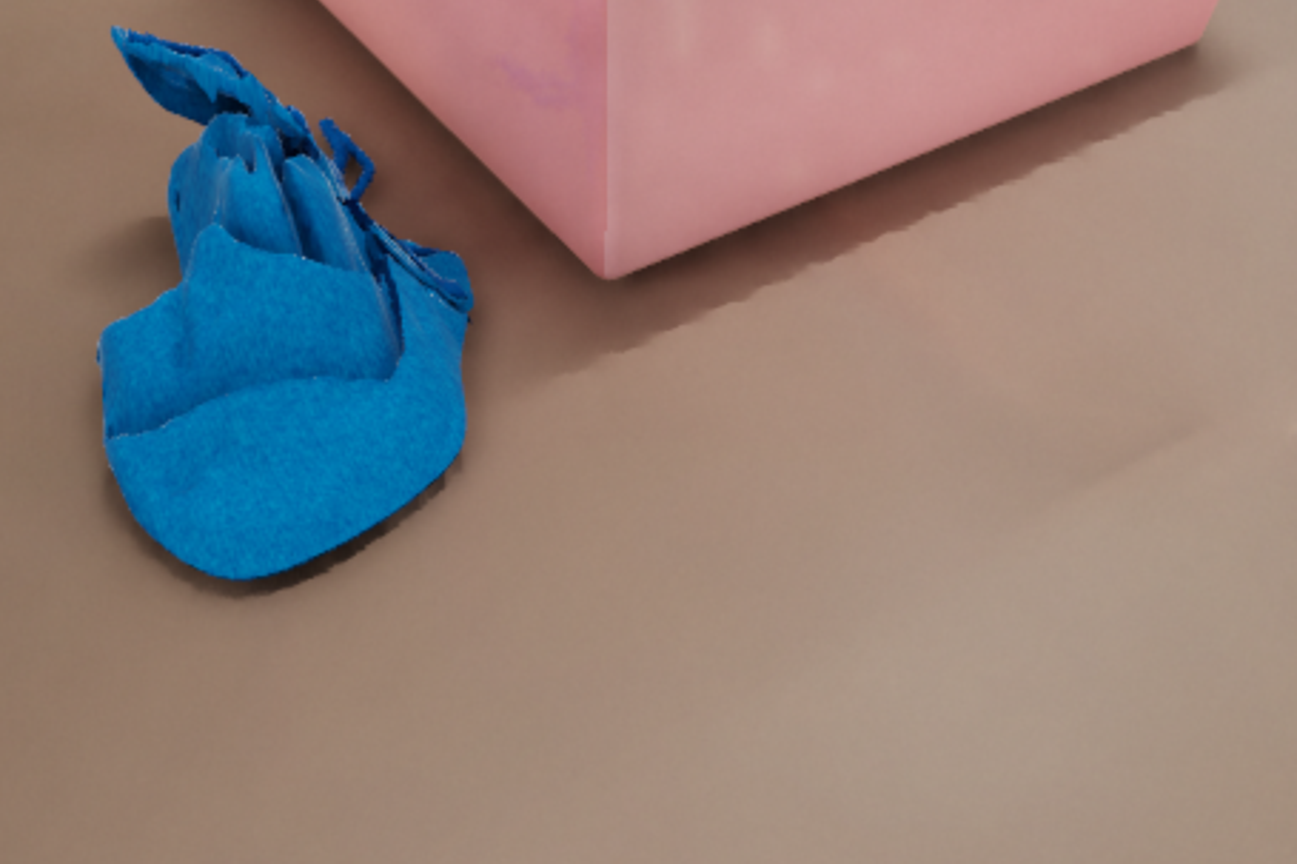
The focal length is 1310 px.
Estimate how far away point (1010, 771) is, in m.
0.311
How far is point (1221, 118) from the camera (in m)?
0.523
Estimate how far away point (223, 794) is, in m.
0.285
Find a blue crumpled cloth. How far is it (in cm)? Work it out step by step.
Location: (272, 394)
Edge pixels: (274, 575), (295, 108)
Apparent span = √((295 − 274)² + (575 − 108)²) = 467 px
Physical span ≈ 12.5 cm
Distance from the camera = focal length × physical span ÷ apparent span = 1310 × 12.5 ÷ 467 = 35.1 cm
